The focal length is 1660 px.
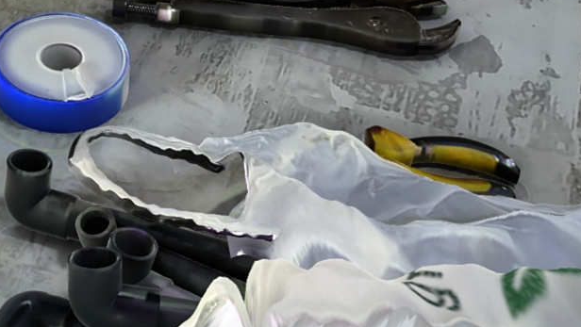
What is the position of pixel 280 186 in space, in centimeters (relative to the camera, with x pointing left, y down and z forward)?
(0.5, 1.2, 90.7)

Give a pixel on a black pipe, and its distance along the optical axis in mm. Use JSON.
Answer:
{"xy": [149, 315], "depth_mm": 848}

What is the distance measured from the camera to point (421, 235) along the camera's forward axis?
897 mm

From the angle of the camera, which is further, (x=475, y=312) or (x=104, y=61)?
(x=104, y=61)

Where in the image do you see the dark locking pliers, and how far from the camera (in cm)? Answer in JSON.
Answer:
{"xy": [293, 7], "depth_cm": 110.5}

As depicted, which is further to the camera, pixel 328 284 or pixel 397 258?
pixel 397 258

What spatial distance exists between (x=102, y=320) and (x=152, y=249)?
65mm

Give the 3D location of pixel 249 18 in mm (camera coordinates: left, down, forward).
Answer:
(27, -95, 1083)

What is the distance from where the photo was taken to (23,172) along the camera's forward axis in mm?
917

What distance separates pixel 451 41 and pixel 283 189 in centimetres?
24.5

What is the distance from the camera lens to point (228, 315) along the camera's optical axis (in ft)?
2.470

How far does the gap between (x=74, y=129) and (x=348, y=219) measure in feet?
0.673

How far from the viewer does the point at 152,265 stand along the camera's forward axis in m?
0.915

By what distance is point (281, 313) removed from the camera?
75.3cm

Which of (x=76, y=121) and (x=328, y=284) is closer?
(x=328, y=284)

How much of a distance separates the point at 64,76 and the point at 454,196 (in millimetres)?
251

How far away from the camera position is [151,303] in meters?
0.849

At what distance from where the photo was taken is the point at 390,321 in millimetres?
768

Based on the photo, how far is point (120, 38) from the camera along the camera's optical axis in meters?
1.037
